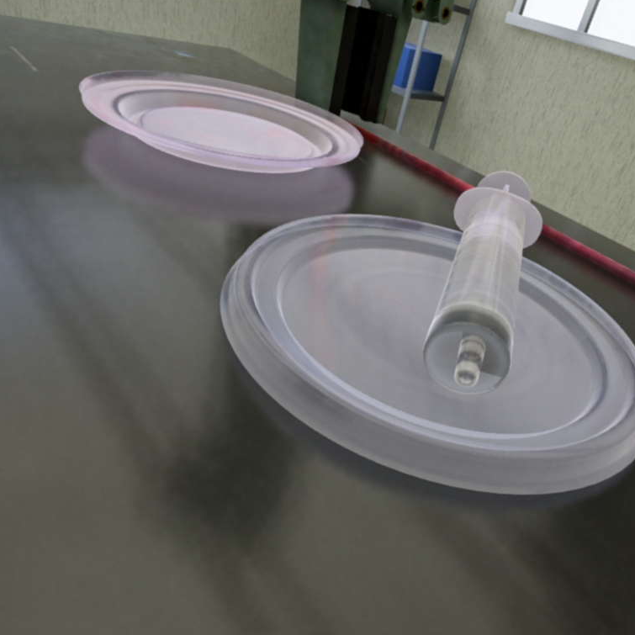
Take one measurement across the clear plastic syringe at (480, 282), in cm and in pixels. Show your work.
True span: about 1.6 cm
Edges: (448, 275), (517, 291)
Span in pixels = sqrt((517 - 448)^2 + (291 - 275)^2) = 71 px
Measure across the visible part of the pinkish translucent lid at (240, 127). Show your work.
True span: about 9.9 cm
Edges: (81, 95), (359, 151)
Span in pixels = sqrt((359 - 81)^2 + (151 - 95)^2) = 284 px
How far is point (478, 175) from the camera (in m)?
0.256
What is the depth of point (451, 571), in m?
0.072
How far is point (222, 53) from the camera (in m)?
0.364
